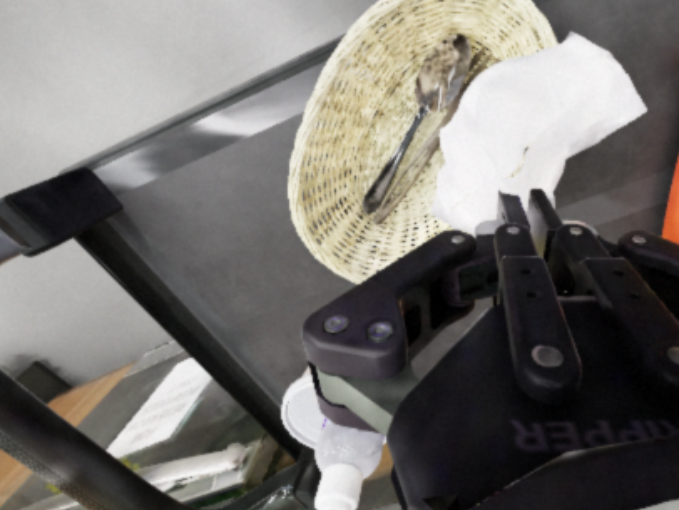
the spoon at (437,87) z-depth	265 mm
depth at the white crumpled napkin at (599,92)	122 mm
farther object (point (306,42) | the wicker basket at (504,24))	point (306,42)
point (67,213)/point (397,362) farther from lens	point (67,213)
